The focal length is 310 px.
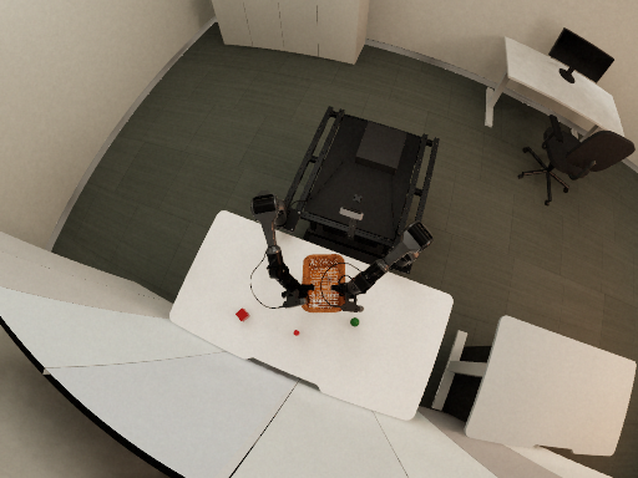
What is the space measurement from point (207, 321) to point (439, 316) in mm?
1152

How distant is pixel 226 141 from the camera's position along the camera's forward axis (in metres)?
2.69

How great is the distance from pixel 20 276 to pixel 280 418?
954 millimetres

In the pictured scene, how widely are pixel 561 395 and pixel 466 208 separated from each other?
5.367ft

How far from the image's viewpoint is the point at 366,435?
0.90m

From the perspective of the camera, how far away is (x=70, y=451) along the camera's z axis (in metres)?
0.73

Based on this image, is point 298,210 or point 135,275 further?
point 135,275

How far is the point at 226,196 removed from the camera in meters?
2.50

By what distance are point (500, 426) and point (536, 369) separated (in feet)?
1.21

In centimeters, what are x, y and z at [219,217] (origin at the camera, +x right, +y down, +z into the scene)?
(-53.8, -11.9, 164.9)

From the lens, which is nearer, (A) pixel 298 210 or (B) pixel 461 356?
(A) pixel 298 210

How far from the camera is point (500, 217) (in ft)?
7.82

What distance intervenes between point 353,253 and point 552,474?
1765 mm

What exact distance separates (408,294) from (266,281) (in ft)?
2.31

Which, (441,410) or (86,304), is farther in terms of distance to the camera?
(441,410)

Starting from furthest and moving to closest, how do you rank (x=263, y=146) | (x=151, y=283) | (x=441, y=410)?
(x=263, y=146), (x=151, y=283), (x=441, y=410)

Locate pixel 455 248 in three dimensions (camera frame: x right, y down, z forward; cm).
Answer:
(106.9, 7.3, 230.6)

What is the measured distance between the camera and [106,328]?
0.81m

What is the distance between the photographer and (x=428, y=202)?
243.9cm

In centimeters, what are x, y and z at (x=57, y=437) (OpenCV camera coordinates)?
(-102.0, 77.7, 74.6)

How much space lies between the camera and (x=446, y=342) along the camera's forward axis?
6.800 feet

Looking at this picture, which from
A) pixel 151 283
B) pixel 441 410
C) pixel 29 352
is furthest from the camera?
pixel 151 283

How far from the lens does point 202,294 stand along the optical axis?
4.958 ft
